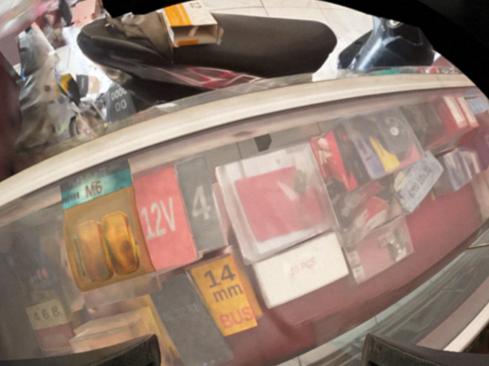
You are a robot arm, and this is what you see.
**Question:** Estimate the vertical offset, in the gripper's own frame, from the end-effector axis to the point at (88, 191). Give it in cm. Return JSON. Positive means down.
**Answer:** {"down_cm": -5.6}

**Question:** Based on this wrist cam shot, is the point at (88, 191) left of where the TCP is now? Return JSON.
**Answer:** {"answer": true}

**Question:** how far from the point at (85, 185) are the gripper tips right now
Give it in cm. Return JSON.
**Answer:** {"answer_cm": 19.0}

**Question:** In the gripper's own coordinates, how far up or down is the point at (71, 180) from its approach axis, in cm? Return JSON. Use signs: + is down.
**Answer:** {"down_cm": -6.6}

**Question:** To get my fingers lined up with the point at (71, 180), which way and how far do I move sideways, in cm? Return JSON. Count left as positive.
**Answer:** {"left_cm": 16.1}

